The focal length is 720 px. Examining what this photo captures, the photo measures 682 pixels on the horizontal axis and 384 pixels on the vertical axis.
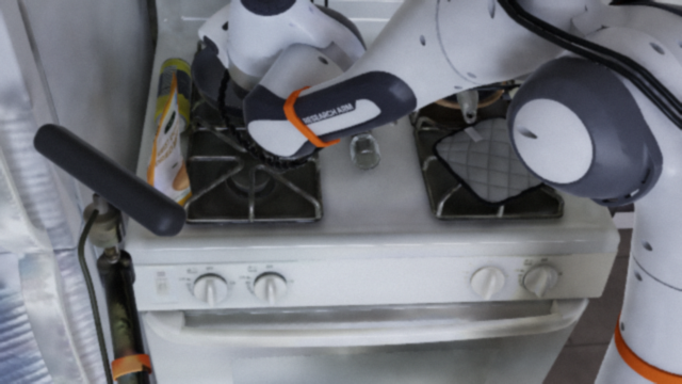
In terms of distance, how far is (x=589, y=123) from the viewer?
0.498m

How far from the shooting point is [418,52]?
0.656 meters

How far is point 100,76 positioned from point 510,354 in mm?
854

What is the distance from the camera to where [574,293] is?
1180 millimetres

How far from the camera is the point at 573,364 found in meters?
2.013

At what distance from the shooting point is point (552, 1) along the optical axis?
56.3 centimetres

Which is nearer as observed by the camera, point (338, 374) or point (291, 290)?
point (291, 290)

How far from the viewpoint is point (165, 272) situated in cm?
106.5

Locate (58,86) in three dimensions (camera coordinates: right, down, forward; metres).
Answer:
(-0.324, -0.120, 0.818)

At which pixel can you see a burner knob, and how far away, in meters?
[490,283], 1.107 meters

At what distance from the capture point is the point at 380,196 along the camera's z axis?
1.156 metres

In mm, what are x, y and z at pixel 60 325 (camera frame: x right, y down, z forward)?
(-364, 173, 927)

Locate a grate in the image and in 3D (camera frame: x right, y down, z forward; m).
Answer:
[200, 158], at (-0.221, -0.053, 1.131)

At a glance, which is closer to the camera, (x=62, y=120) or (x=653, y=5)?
(x=653, y=5)

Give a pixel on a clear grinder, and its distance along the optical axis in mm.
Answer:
(361, 147), 1163 mm

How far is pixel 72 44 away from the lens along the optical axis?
2.907 ft

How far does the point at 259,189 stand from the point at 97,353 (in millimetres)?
348

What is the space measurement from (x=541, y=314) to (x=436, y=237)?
0.903ft

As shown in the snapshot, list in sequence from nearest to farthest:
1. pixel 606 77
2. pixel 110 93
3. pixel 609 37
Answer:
pixel 606 77, pixel 609 37, pixel 110 93

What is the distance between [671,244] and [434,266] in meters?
0.577
